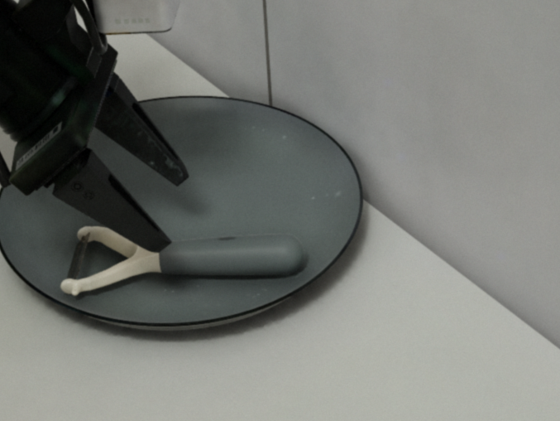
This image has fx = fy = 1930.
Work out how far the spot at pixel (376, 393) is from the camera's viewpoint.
1074 millimetres
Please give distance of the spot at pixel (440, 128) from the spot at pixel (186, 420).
222 millimetres
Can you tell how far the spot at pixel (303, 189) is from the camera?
1205 millimetres
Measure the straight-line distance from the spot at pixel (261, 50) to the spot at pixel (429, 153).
170 millimetres
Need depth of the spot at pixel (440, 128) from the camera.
1111 millimetres
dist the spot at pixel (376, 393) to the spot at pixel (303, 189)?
179 millimetres
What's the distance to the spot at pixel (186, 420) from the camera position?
1063 millimetres
